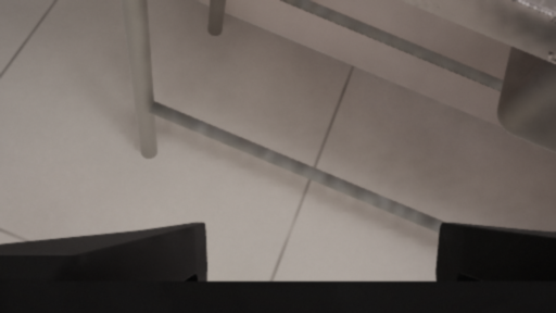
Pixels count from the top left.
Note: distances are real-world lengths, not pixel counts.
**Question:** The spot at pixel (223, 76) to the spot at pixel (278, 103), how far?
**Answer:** About 15 centimetres.

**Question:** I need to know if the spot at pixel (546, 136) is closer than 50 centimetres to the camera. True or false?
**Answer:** False.

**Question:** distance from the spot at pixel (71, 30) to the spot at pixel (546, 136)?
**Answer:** Around 113 centimetres.

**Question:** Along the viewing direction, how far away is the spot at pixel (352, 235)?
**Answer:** Estimated at 129 centimetres.

